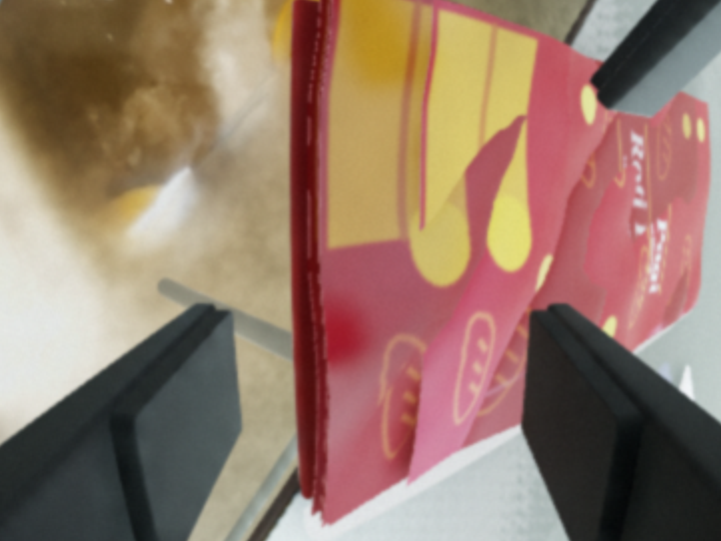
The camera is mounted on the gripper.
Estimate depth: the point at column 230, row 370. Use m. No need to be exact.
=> 0.09 m
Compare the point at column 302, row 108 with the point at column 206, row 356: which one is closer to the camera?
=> the point at column 206, row 356
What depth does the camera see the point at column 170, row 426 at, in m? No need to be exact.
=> 0.07 m
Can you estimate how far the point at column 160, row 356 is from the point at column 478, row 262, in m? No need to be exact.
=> 0.08 m
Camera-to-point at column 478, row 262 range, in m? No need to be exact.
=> 0.13 m
